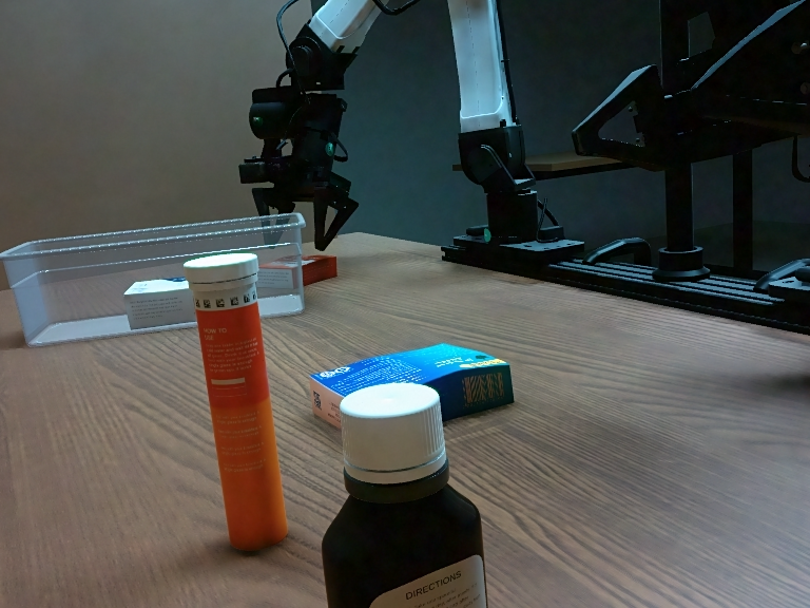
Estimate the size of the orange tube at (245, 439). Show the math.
Physical size ~ 12.4 cm
Endpoints: (224, 290), (261, 549)
Apparent size = sqrt((261 - 224)**2 + (549 - 290)**2) = 262 px
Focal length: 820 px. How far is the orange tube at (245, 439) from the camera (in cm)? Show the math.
Depth = focal length * physical size / apparent size = 820 * 12.4 / 262 = 38.8 cm
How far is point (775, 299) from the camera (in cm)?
68.1
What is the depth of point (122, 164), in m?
1.320
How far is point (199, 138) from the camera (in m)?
1.374
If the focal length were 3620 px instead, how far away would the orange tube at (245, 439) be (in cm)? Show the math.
Depth = focal length * physical size / apparent size = 3620 * 12.4 / 262 = 171.3 cm
